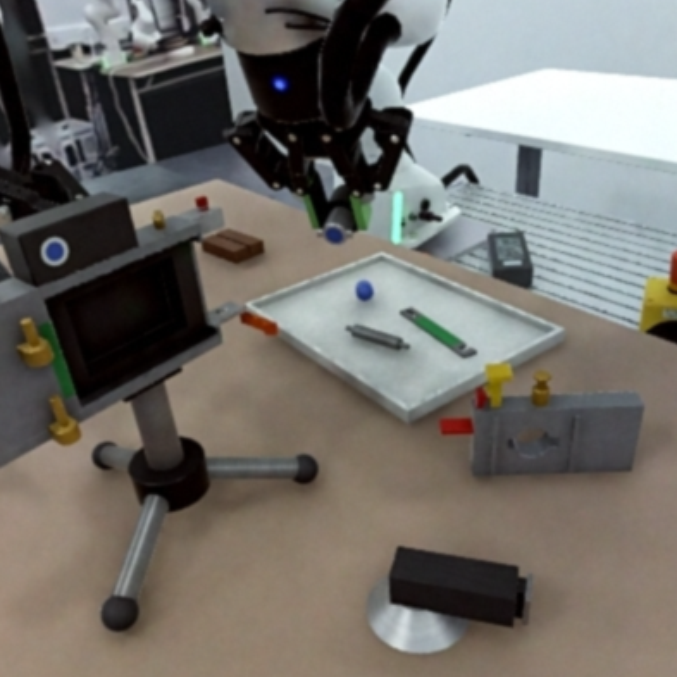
Q: Where along the depth axis is the emergency stop button seen at 669,302, counting from the camera, in centimeters? Just the number.
A: 79.6
Q: What depth would a depth sensor at the camera report for the grey rectangular plate seen at 591,433, in centimeters? Just the number.
A: 43.4
Q: Judging by depth only, is the tray seen at 515,338 nearer to the viewer than the flash gun seen at 405,607? Yes or no?
A: No.
Q: How far away does point 95,646 sit from the point where this was shot, in centimeters? Just the number.
A: 36.1
Q: Depth of point 429,660 from the viewer, in centimeters? Just the number.
A: 33.9
Q: Depth reading at the long green strip seen at 448,341, in centimeters? Just the number.
A: 59.9
